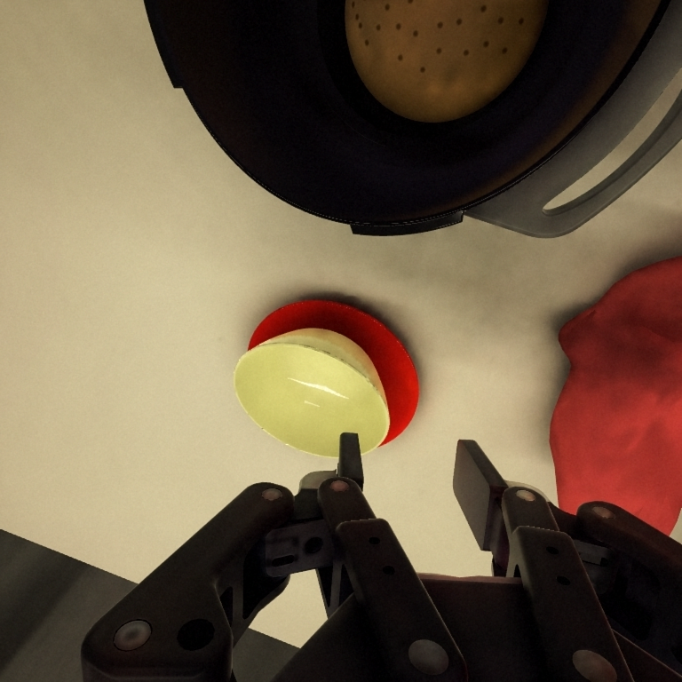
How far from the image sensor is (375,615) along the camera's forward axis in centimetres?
7.5

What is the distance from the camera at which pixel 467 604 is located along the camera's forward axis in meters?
0.087

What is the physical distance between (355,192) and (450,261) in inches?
3.13

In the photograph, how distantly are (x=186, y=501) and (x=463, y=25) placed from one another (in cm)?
36.4

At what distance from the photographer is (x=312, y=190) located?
0.130 meters

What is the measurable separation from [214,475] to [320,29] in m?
0.291

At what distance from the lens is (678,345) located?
0.159 meters

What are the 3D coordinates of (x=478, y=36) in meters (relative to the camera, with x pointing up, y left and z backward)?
(0.095, -0.043, -0.138)

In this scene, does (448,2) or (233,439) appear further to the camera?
(233,439)

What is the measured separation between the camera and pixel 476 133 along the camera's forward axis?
0.560 ft

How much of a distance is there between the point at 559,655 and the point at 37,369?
0.374 metres

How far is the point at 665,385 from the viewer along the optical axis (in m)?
0.170

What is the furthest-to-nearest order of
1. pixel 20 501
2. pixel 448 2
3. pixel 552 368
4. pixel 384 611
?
pixel 20 501 > pixel 552 368 > pixel 448 2 > pixel 384 611

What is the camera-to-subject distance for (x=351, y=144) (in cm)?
18.1

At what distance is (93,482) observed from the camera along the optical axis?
0.392m

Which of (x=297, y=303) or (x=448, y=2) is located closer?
(x=448, y=2)

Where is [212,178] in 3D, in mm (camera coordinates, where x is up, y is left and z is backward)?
(80, 63, -216)

